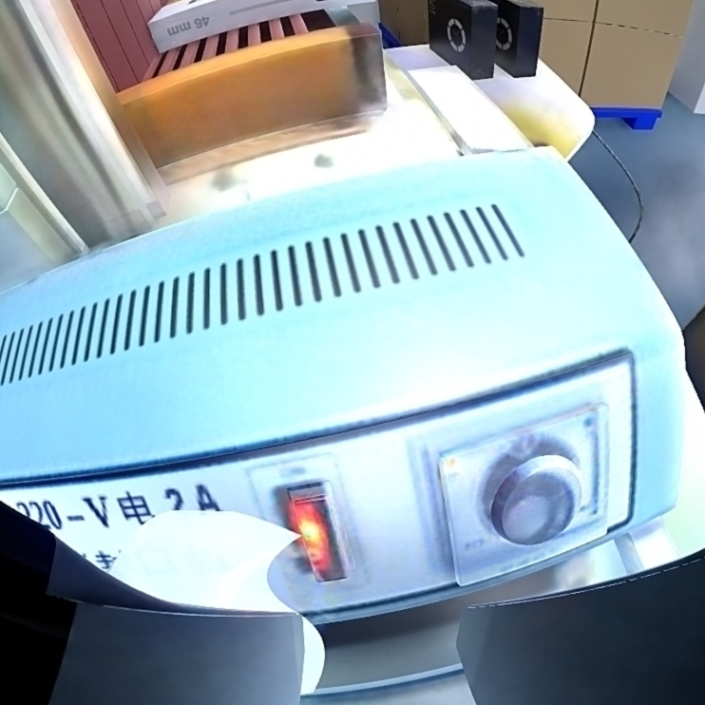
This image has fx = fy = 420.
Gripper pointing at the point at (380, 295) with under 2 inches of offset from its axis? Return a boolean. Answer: False
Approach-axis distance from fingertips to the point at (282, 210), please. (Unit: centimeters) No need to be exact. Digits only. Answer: 9
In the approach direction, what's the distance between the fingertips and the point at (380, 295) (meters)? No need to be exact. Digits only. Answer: 0.06
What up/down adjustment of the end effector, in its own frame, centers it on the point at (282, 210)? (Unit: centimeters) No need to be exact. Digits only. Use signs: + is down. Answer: -10
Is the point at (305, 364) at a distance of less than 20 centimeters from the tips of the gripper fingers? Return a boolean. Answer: True
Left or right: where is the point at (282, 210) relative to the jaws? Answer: left
